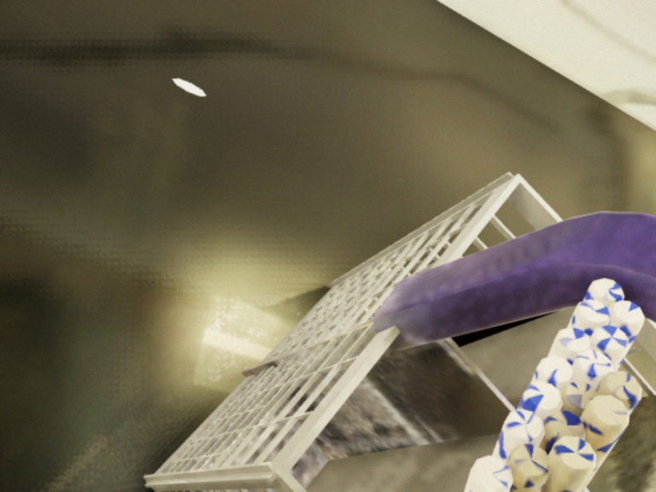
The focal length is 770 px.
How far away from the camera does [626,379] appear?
0.449 ft

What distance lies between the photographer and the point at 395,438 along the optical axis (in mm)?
284

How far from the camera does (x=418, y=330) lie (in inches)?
8.33

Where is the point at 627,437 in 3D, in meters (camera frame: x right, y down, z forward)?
(0.111, 0.071, 0.284)

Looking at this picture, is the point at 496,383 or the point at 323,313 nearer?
the point at 496,383

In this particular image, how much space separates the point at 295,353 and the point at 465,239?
0.08 metres

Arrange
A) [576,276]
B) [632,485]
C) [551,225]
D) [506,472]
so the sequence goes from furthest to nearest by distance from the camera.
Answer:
[632,485]
[551,225]
[576,276]
[506,472]

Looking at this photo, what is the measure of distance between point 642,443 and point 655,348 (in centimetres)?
3.4

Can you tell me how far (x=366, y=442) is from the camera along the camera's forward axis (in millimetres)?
299

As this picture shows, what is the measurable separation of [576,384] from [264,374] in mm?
178

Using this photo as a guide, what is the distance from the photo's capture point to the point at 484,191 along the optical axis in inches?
10.77

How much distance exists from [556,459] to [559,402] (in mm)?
14

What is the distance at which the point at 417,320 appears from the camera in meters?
0.21

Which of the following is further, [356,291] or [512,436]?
[356,291]

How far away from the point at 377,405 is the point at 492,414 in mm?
50

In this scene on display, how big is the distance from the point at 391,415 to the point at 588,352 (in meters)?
0.14

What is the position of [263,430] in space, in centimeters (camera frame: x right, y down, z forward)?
(-2.7, 7.7, 32.0)

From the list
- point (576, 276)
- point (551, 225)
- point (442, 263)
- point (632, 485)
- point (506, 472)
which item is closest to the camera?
point (506, 472)

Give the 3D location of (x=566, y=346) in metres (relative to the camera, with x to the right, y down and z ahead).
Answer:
(0.046, 0.019, 0.148)

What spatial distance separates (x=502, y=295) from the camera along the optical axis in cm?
18.3

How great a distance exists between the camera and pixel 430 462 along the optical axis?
0.852ft

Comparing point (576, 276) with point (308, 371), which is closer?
point (576, 276)

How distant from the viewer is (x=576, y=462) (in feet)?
0.41
